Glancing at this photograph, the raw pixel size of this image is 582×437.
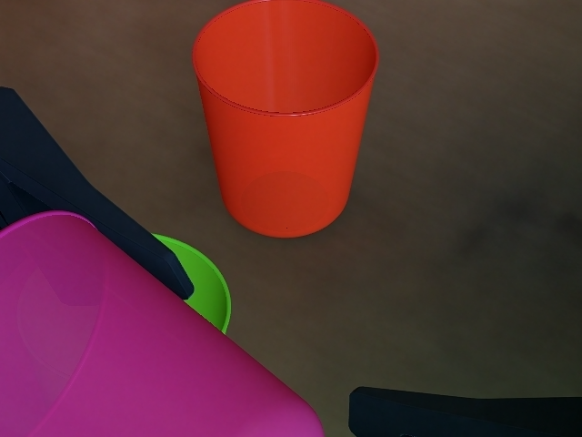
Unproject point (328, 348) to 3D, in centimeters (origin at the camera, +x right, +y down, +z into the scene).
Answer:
(1.5, 5.3, 81.3)

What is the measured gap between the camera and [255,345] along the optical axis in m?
0.814

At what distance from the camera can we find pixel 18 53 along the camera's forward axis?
94.9 centimetres

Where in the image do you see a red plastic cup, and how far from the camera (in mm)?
[316,96], 872 mm

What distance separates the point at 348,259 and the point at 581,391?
118mm

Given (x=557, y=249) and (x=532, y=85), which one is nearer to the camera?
(x=557, y=249)

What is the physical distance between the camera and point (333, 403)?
792 mm

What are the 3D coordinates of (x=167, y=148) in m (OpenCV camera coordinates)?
(-0.056, -0.032, 0.901)

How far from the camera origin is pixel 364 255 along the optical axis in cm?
85.2

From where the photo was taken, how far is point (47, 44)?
3.130 feet

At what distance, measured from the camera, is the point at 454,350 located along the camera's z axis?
81.3 centimetres

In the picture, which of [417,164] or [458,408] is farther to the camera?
[417,164]

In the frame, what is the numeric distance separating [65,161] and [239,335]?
316 millimetres

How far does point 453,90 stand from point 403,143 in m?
0.045

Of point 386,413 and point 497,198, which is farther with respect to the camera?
point 497,198

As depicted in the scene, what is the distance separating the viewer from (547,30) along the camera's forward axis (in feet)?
3.161

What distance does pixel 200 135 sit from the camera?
2.977ft
